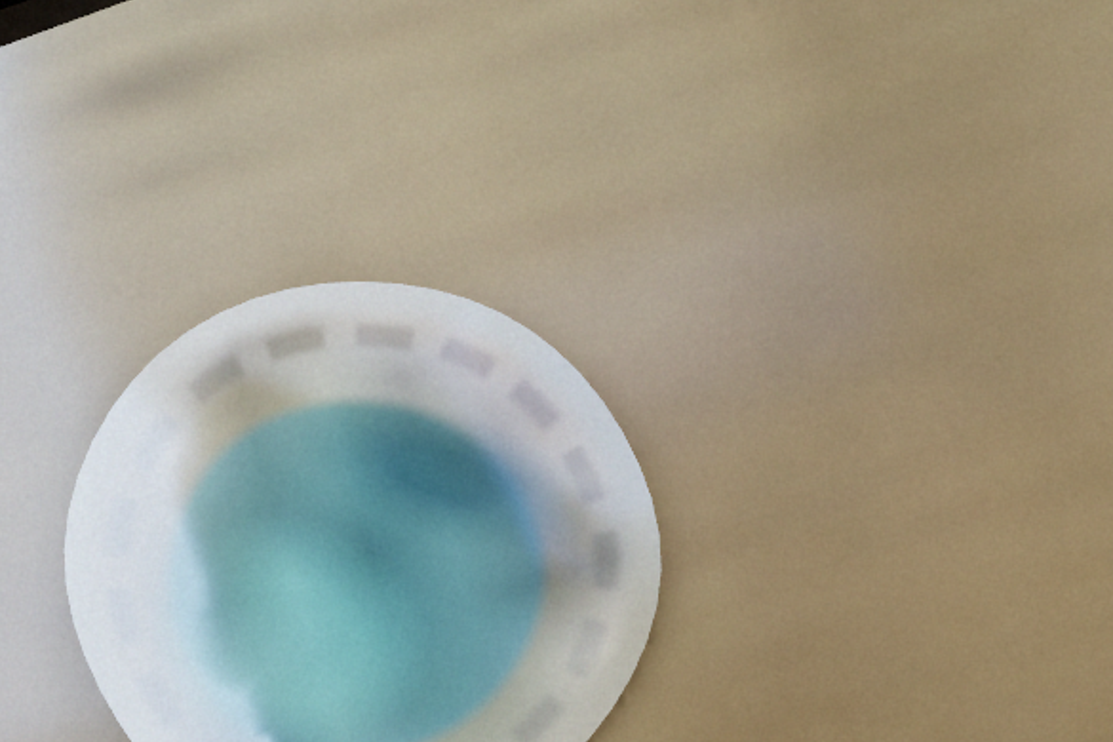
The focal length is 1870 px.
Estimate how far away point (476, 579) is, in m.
0.20
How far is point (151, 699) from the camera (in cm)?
20.2
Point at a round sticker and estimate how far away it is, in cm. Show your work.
Pixel: (335, 520)
Opposite edges: (101, 690), (621, 430)
Size in the image = sqrt((621 - 101)**2 + (690 - 430)**2) = 581 px
True size ~ 6.3 cm
Depth = focal length * true size / size in the image = 1870 * 6.3 / 581 = 20.3 cm
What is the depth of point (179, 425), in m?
0.20
